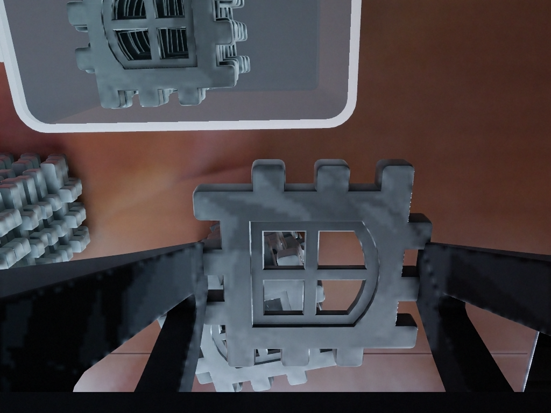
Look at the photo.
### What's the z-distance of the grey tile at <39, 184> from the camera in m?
approx. 0.194 meters

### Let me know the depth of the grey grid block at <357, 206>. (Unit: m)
approx. 0.089 meters

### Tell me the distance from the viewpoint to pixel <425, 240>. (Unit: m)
approx. 0.092 meters

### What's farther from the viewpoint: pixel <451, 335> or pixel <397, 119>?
pixel <397, 119>

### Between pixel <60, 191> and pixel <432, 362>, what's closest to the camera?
pixel <60, 191>

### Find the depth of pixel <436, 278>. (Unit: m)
approx. 0.086 meters

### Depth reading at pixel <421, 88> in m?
approx. 0.199 meters

